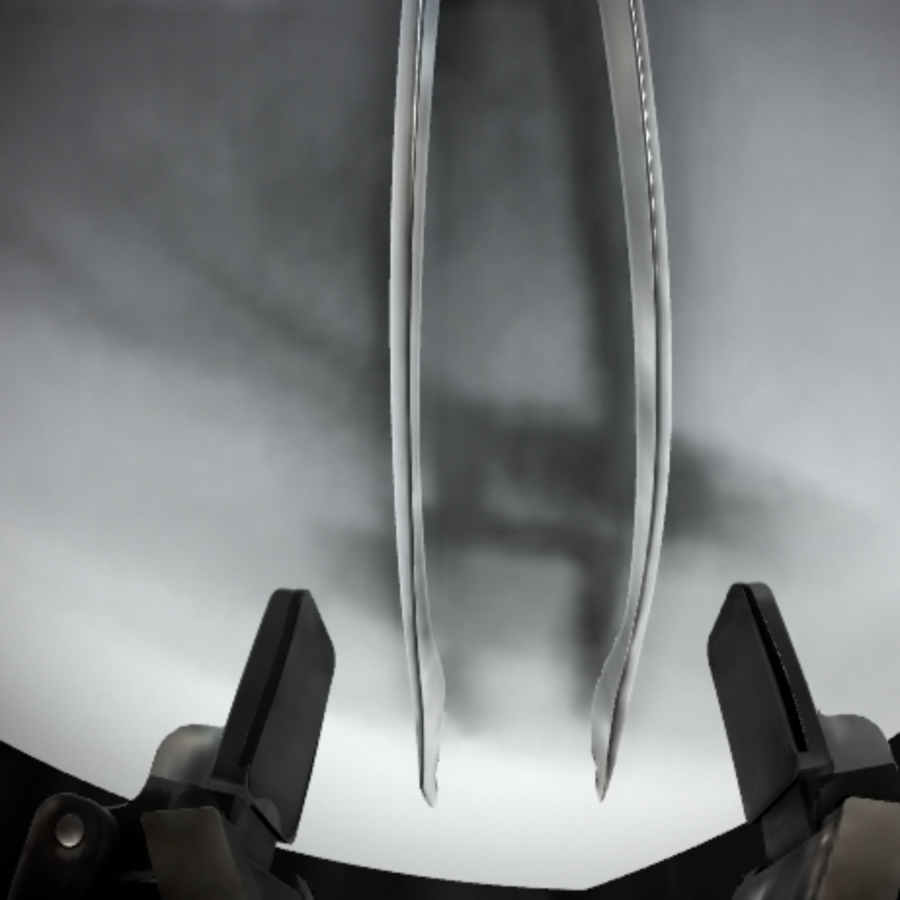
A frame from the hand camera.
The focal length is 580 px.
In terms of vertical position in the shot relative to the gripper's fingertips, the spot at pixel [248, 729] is further down.
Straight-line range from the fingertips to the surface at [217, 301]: 0.079 metres.
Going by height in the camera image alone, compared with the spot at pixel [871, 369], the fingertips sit lower.
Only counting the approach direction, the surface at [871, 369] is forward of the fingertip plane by 0.025 metres.
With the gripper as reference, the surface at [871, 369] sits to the right.
